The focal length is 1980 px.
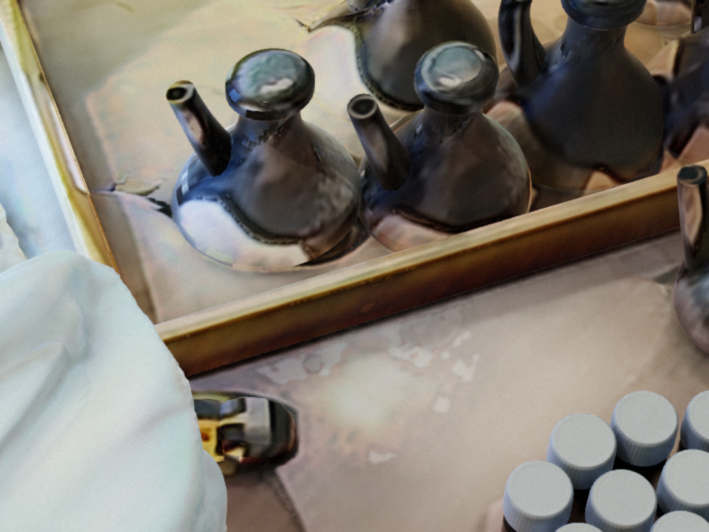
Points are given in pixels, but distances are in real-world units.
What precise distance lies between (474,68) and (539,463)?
0.172 metres

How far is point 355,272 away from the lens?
2.822 ft

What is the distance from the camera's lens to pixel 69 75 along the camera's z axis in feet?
3.129

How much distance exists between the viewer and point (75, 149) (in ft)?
3.042

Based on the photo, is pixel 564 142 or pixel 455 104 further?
pixel 564 142

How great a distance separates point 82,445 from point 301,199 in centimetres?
17.2

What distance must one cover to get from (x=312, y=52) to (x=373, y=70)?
0.142ft

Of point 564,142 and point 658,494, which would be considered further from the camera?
point 564,142

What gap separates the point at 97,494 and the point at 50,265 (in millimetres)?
89

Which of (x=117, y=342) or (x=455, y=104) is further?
(x=455, y=104)

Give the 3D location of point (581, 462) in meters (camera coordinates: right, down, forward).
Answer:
(0.090, 0.078, 0.784)

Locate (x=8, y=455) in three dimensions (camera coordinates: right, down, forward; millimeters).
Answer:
(-132, 73, 757)

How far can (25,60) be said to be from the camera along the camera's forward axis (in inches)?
36.63

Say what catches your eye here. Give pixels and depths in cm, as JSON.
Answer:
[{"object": "dark ceramic pot", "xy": [270, 197], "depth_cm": 86.7}]

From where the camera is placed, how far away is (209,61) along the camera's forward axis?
96.0cm

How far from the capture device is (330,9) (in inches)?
38.63

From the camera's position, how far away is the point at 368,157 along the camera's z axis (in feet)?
2.837

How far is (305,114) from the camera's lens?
94.2 centimetres
